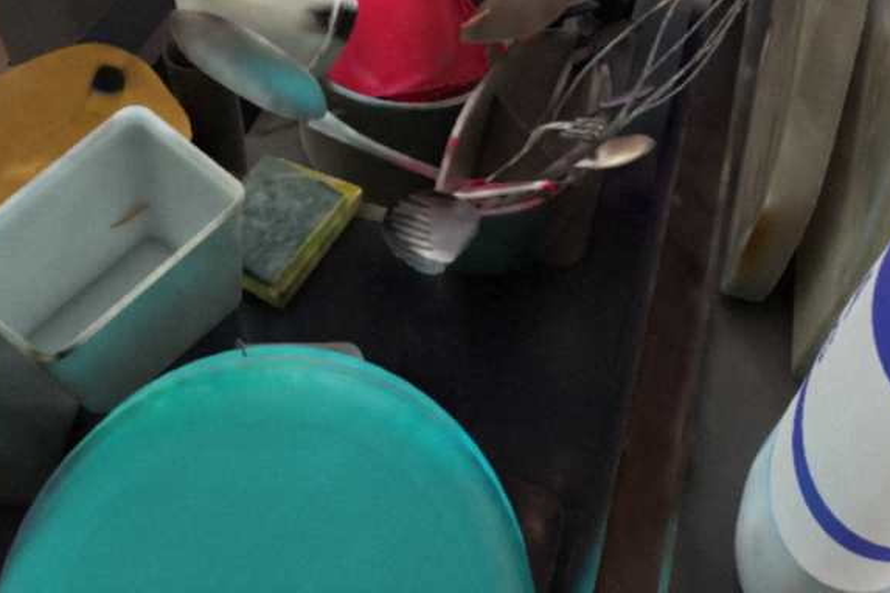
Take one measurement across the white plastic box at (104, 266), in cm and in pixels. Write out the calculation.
Physical size ≈ 16.7 cm
Opposite edges: (14, 344), (220, 167)
Size in the image = √((220 - 14)² + (344 - 167)²) = 272 px
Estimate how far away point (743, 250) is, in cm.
32.1
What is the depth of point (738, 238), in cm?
33.9
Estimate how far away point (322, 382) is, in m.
0.375
